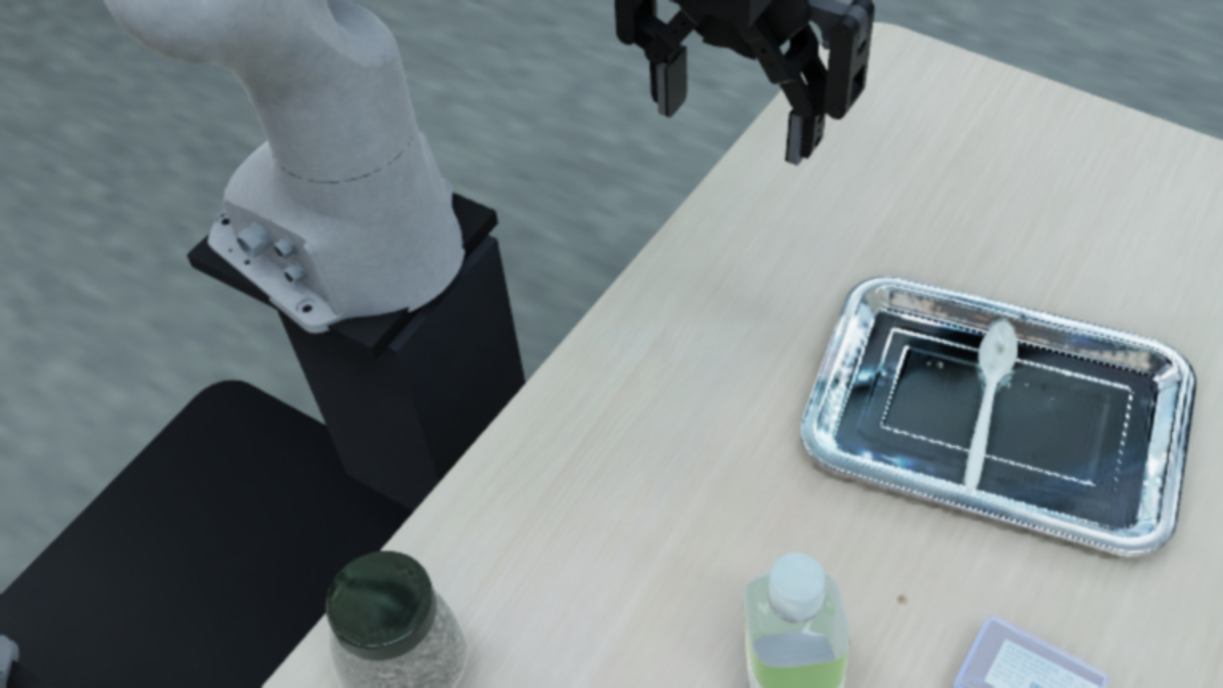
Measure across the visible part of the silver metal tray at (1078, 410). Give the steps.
Real span ≈ 26.3 cm
Edge pixels: (823, 357), (1186, 461)
Span in the image = sqrt((1186 - 823)^2 + (461 - 357)^2) = 378 px
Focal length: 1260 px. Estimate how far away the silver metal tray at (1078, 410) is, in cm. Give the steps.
Distance = focal length * real span / span in the image = 1260 * 26.3 / 378 = 87.7 cm
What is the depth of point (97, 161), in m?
2.24
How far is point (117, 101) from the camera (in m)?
2.33
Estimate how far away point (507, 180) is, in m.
2.14
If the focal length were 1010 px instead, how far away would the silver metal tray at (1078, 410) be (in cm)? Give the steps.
Distance = focal length * real span / span in the image = 1010 * 26.3 / 378 = 70.3 cm
